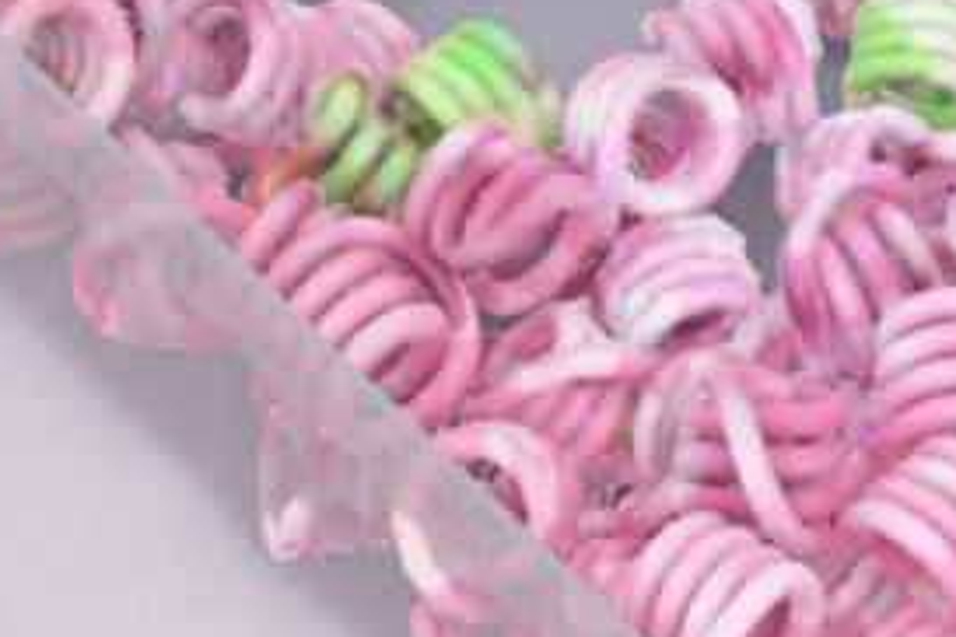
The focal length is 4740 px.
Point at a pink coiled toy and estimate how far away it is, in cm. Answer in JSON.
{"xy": [796, 442], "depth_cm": 97.1}
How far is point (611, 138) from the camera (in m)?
1.002
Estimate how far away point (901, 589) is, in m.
0.961
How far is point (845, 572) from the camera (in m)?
0.969
